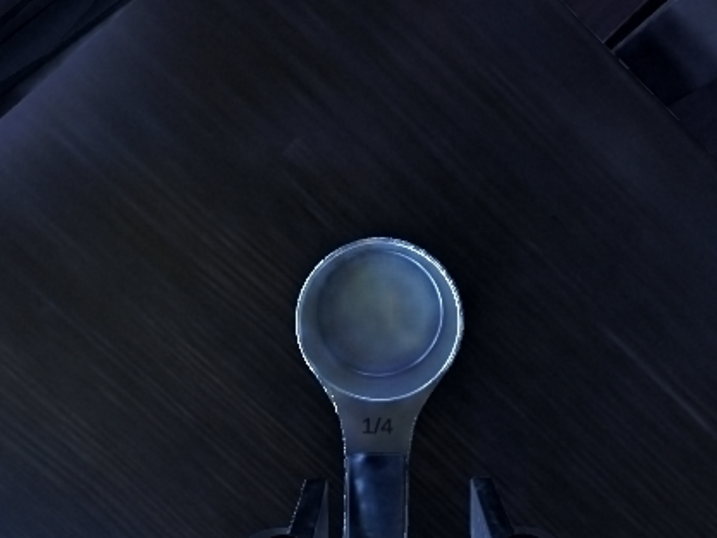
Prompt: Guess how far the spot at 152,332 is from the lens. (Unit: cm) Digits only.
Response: 20.8

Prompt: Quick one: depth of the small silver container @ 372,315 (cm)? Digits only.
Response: 20.3

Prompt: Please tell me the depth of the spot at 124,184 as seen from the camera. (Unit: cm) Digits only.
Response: 20.6

